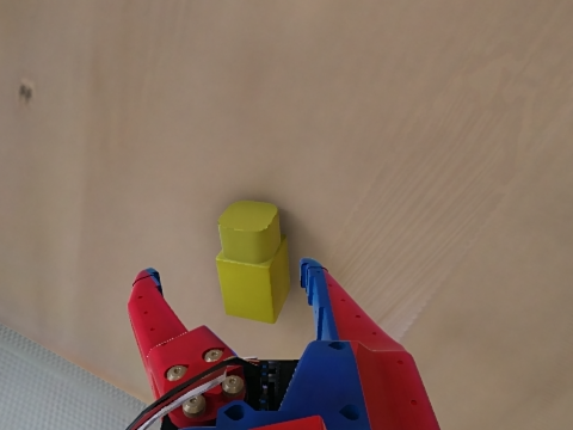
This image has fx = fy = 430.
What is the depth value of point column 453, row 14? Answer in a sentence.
Point column 453, row 14 sits about 16.2 cm away.
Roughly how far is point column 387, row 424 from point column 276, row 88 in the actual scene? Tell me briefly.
Around 15.0 cm, point to point.
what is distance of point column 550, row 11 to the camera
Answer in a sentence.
It's 15.3 cm away.
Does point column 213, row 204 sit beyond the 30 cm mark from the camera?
no
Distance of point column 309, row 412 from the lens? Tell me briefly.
Somewhere near 9.2 cm.
